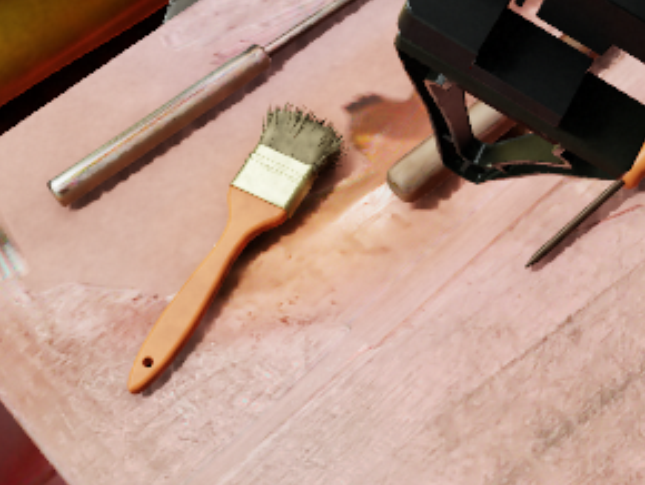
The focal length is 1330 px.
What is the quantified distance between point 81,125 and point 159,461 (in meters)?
0.235

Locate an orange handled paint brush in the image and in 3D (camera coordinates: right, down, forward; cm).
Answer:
[256, 205], at (-3.5, -2.0, 73.3)

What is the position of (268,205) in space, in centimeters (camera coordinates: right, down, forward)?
(-2.9, -2.0, 73.2)

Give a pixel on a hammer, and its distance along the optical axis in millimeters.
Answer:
(410, 179), 717 millimeters

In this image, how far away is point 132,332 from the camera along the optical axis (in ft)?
2.365

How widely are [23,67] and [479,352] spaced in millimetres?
547

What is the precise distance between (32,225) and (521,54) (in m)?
0.522

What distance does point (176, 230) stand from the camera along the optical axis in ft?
2.474

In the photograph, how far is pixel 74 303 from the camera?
739 mm

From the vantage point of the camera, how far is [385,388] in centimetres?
67.1

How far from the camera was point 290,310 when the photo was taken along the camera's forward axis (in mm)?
708

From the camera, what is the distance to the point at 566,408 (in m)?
0.644

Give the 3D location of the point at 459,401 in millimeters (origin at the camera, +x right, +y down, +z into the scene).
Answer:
(67, 78, 658)

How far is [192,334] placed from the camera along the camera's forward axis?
70.8 cm

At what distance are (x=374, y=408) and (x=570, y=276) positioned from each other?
12.1cm

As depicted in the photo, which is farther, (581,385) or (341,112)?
(341,112)

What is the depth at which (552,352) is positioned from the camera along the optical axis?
662 millimetres
